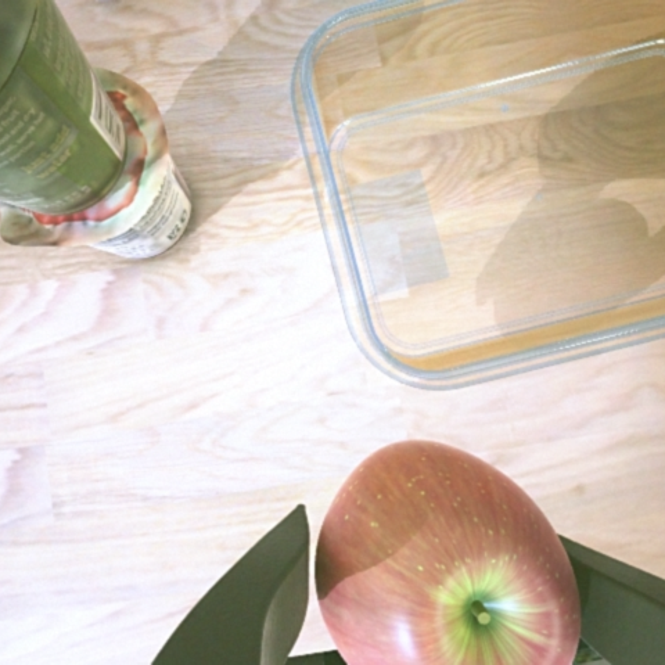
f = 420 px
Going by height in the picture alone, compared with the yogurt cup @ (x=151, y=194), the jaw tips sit lower.
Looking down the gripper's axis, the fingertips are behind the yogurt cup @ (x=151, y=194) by 5.2 centimetres.
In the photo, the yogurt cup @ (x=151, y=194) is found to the left of the gripper.
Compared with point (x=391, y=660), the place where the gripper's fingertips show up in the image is higher.
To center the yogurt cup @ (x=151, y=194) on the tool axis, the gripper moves 11.4 centimetres left and 13.9 centimetres up.
